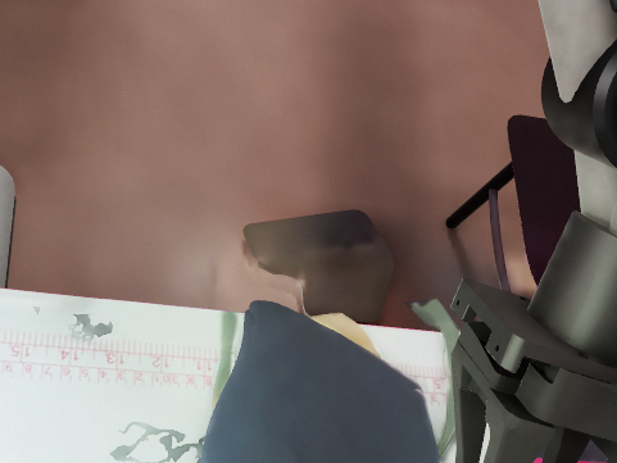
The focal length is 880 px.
When the surface at (584, 264) and the dark navy fabric near (307, 443) are compared by distance to the camera, the closer is the surface at (584, 264).
When the surface at (586, 35) and the surface at (470, 302) are compared by distance to the camera, the closer is the surface at (586, 35).
When the surface at (339, 323) and the surface at (563, 334) are compared by distance to the camera, the closer is the surface at (563, 334).
